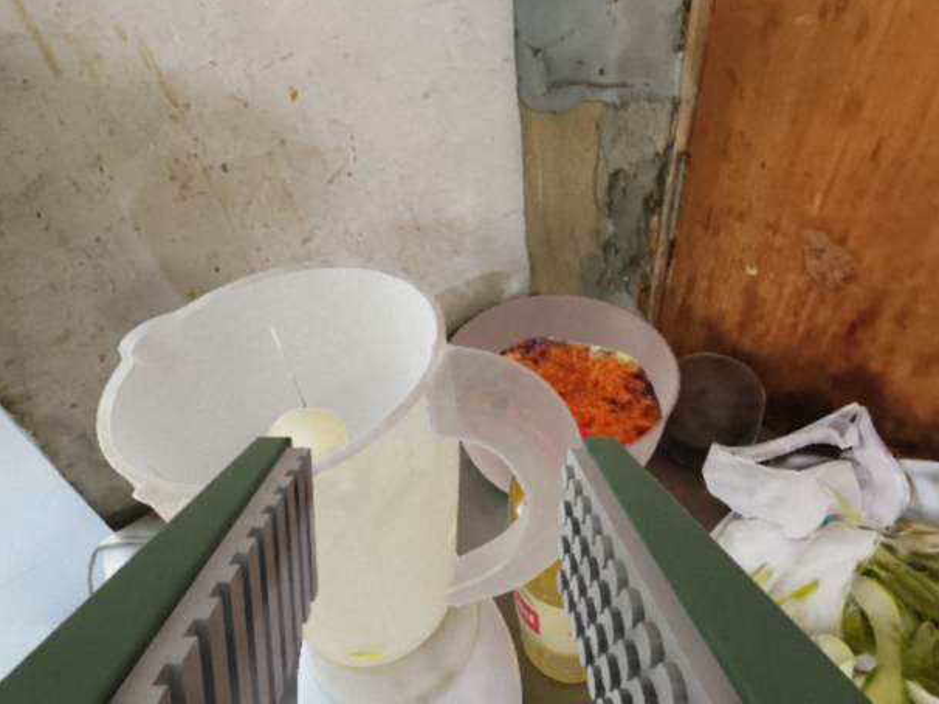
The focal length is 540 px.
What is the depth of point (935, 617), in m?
0.377
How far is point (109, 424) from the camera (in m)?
0.210
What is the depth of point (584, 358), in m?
0.678
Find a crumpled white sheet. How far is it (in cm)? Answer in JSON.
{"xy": [791, 506], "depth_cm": 42.8}
